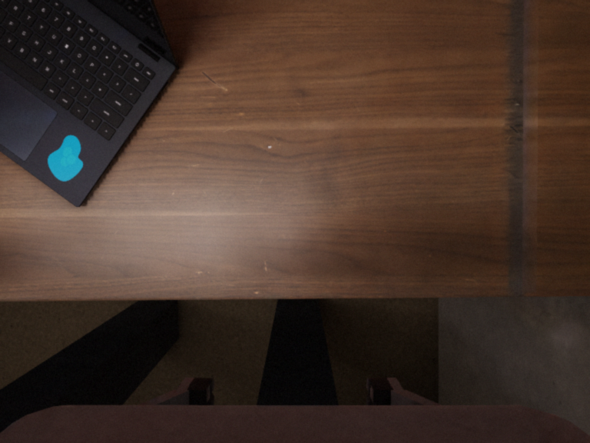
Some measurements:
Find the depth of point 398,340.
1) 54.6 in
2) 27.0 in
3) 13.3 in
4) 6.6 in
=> 1
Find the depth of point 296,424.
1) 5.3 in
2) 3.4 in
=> 1
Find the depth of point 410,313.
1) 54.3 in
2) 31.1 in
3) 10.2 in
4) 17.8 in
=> 1
